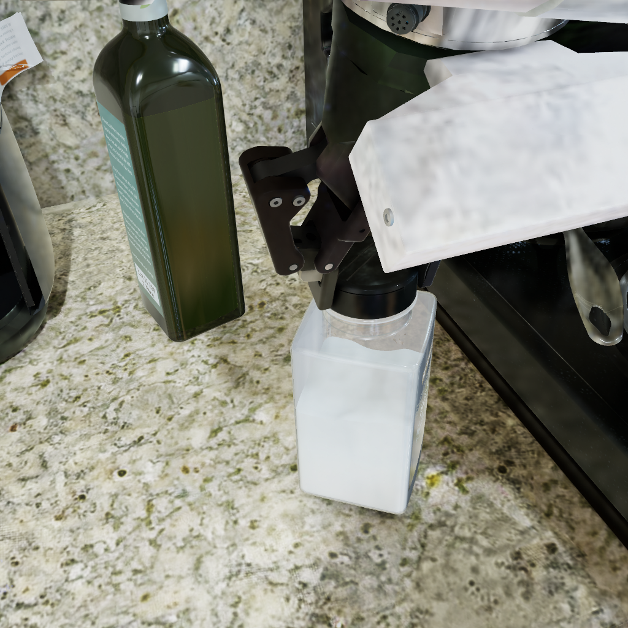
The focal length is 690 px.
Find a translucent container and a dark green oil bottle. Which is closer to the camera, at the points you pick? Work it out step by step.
Translucent container: pixel (366, 395), depth: about 38.4 cm
Dark green oil bottle: pixel (194, 210), depth: about 51.6 cm
Depths: 38.4 < 51.6
Closer: translucent container
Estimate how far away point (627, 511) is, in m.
0.428
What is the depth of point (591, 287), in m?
0.413
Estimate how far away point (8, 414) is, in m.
0.524
